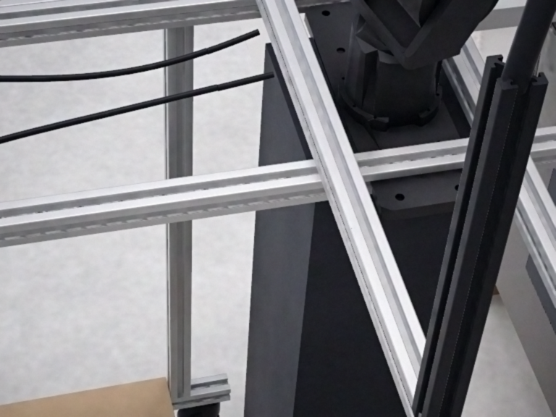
| direct distance the surface at (359, 114)–the surface at (515, 71) (mm) | 379 |
| the surface at (310, 338) depth (mm) | 1039 |
| est. distance the surface at (318, 250) to the surface at (385, 371) (mm) | 172 |
| distance from camera to the surface at (359, 114) (mm) | 946 |
| camera-nearest of the surface at (515, 71) and the surface at (267, 263) | surface at (515, 71) |
| dist the surface at (309, 330) to the surface at (310, 338) (mm) | 10 |
